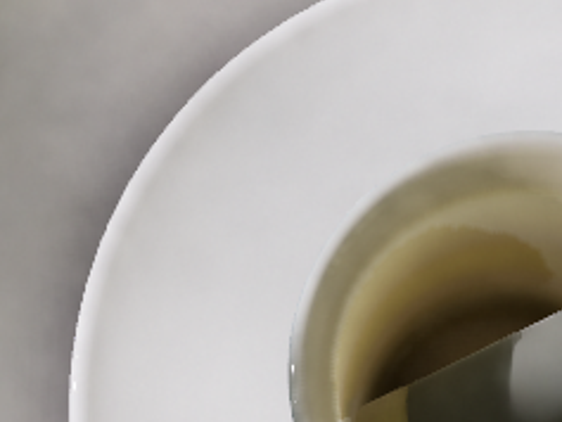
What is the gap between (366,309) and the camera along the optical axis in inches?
14.05

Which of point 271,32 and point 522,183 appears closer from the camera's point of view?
point 522,183

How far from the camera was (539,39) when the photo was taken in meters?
0.40

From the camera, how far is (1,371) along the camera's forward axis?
0.41m

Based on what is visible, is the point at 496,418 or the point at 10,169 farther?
the point at 10,169

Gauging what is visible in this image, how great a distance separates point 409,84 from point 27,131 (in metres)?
0.06

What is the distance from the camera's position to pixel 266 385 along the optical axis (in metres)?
0.40

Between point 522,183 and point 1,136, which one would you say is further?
point 1,136

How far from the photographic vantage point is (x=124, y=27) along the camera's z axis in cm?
41.8

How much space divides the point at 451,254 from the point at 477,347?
0.03 m

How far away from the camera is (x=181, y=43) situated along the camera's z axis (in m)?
0.42

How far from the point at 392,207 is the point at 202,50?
0.09 m

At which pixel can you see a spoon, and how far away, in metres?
[475, 389], 0.355 metres

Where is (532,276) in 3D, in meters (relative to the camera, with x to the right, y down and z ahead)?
(0.037, 0.010, 0.382)

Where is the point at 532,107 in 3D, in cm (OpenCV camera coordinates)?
(4.0, -1.6, 40.4)

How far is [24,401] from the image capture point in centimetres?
40.5

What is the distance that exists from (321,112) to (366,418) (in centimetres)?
5.4

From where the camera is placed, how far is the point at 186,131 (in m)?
0.40
